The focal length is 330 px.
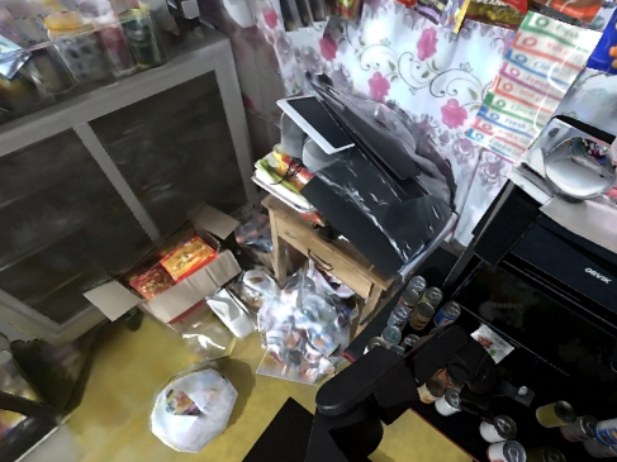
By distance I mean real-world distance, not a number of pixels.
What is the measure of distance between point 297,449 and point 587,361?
1.171m

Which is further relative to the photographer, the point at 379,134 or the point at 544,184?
the point at 379,134

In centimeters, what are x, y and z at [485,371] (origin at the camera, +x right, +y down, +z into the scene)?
(36.2, 28.5, 61.2)

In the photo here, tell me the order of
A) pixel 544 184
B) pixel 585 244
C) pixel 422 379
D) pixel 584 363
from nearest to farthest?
1. pixel 585 244
2. pixel 544 184
3. pixel 422 379
4. pixel 584 363

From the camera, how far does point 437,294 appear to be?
3.033 ft

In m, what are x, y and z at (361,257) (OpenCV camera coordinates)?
(0.185, 0.090, 1.089)

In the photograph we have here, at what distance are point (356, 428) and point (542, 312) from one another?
0.545m

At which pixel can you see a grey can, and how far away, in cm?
[493,433], 71.0 cm

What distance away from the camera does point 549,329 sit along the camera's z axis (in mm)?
734

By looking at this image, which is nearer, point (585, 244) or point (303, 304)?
point (585, 244)

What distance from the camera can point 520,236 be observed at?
20.30 inches

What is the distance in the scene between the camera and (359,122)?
3.007 ft

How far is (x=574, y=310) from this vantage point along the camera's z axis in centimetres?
52.9

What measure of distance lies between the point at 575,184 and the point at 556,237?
8.2 cm

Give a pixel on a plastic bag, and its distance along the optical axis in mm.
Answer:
(316,329), 1487 mm

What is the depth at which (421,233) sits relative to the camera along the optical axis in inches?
38.47

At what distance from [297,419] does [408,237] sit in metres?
1.032

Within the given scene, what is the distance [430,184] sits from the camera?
3.309 ft

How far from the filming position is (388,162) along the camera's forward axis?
859 millimetres
